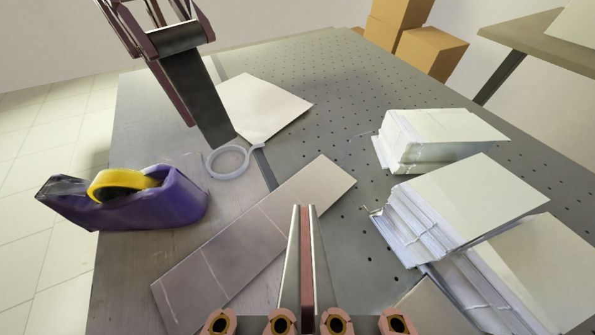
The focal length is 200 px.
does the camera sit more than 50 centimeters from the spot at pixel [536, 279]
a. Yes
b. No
b. No
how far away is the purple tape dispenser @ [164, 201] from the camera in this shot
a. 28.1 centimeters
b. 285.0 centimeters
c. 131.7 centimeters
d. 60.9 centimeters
a. 28.1 centimeters
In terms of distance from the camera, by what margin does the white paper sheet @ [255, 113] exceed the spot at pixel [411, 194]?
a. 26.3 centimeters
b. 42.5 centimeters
a. 26.3 centimeters
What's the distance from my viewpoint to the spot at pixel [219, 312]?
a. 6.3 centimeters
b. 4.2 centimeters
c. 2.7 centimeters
a. 6.3 centimeters
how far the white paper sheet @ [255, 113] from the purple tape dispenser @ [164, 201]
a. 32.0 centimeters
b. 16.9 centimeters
a. 32.0 centimeters
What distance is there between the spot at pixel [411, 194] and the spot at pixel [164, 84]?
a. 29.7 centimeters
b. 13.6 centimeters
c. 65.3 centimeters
a. 29.7 centimeters
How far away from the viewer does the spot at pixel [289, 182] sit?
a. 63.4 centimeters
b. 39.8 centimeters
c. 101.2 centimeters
b. 39.8 centimeters
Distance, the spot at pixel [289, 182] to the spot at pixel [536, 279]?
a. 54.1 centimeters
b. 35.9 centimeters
b. 35.9 centimeters
